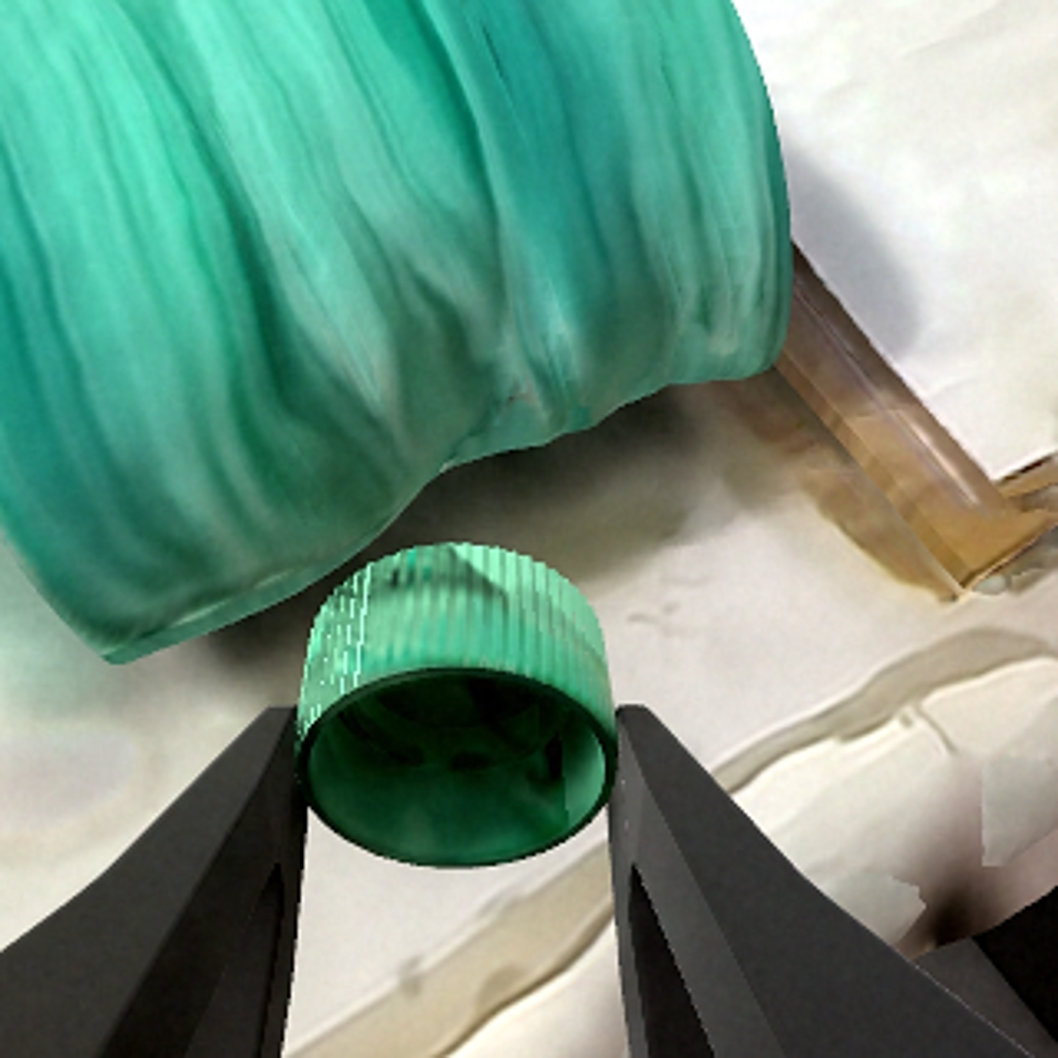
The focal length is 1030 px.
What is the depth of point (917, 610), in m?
0.17
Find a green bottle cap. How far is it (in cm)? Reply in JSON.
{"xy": [434, 689], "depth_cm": 11.4}
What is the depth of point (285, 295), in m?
0.14
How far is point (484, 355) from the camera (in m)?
0.15
